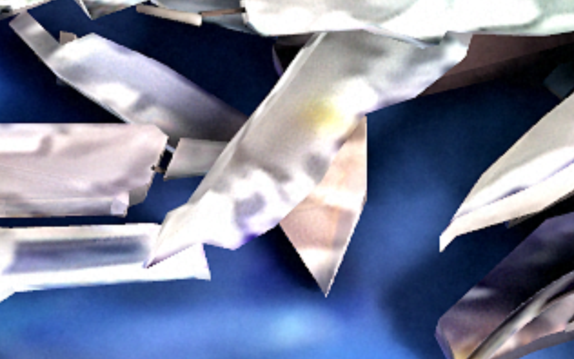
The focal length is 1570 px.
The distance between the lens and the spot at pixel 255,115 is 32.9 cm.
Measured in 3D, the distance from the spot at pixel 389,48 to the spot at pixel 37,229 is 8.4 cm.
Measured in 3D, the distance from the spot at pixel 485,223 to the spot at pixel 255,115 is 5.4 cm.
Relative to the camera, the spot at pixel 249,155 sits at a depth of 31.9 cm.
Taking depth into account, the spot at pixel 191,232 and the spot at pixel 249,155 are 2.0 cm apart.
